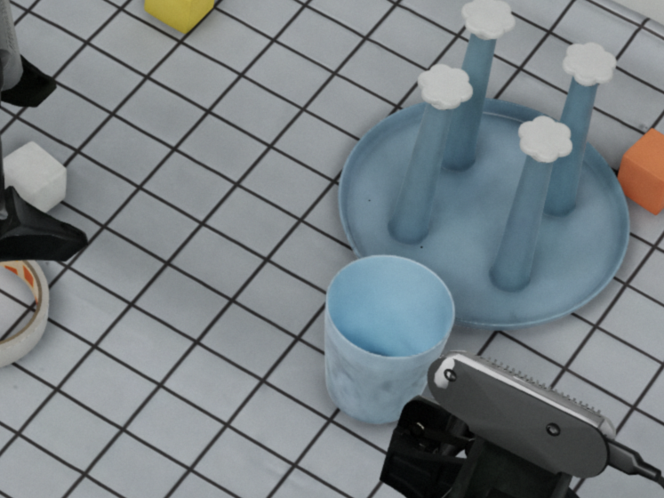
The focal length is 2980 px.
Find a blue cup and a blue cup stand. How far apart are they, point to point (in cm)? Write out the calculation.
Blue cup: at (376, 315), depth: about 177.4 cm
Blue cup stand: at (471, 165), depth: about 189.4 cm
Difference in the image plane: about 11.3 cm
Depth difference = 189.4 - 177.4 = 12.0 cm
Distance = sqrt(difference in the image plane^2 + depth difference^2) = sqrt(11.3^2 + 12.0^2) = 16.5 cm
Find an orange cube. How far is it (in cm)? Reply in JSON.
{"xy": [639, 180], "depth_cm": 187.5}
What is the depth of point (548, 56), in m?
1.964
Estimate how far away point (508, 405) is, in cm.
133.3
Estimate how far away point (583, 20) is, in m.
1.984
